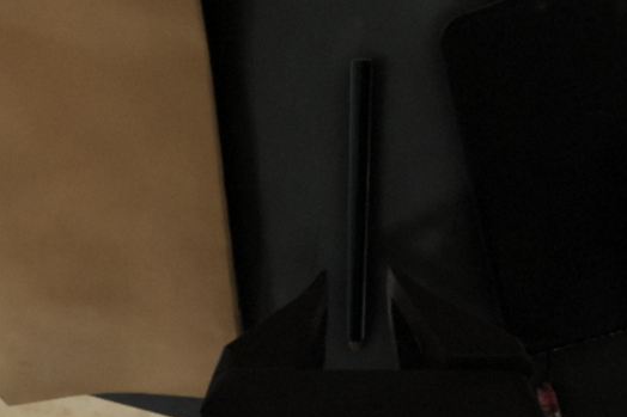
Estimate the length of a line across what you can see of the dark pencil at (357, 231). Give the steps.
Real span ≈ 14.0 cm
Endpoints: (355, 351), (361, 58)
Span in pixels = √((361 − 355)² + (351 − 58)²) = 293 px
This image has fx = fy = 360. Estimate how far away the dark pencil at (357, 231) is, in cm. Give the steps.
Distance from the camera = focal length × real span ÷ span in pixels = 360 × 14.0 ÷ 293 = 17.2 cm
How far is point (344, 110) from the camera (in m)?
0.164
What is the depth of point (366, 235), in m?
0.176
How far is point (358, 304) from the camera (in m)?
0.182
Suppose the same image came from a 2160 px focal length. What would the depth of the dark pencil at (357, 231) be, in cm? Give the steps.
Distance from the camera = focal length × real span ÷ span in pixels = 2160 × 14.0 ÷ 293 = 103.2 cm
